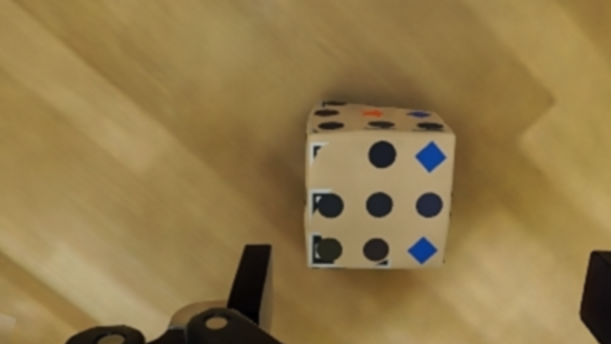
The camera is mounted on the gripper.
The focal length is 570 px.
What depth would a depth sensor at the camera report for the surface at x=293, y=104, in centimeters? Tell me briefly.
Answer:
In camera coordinates, the surface at x=293, y=104 has a depth of 26.7 cm.
For this image, determine the depth of the surface at x=323, y=66. Give it in centimeters. Tell me briefly.
Answer:
Relative to the camera, the surface at x=323, y=66 sits at a depth of 26.1 cm.
how far away is the surface at x=293, y=104 from the surface at x=323, y=66
Give it in centimeters. Tell me briefly.
Answer:
The Euclidean distance from the surface at x=323, y=66 to the surface at x=293, y=104 measures 2.2 cm.
Say the depth of the surface at x=66, y=252. Give it in centimeters. Tell me briefly.
Answer:
Along the camera's viewing axis, the surface at x=66, y=252 is 29.3 cm out.
how far away is the surface at x=552, y=298 from the camera in this shot
Give it in centimeters. Tell me briefly.
Answer:
Measured from the camera, the surface at x=552, y=298 is 29.0 cm away.
Quick check: how far is the surface at x=71, y=252 from the surface at x=88, y=180, in centimeters? Tell me briefly.
Answer:
The distance of the surface at x=71, y=252 from the surface at x=88, y=180 is about 4.0 cm.
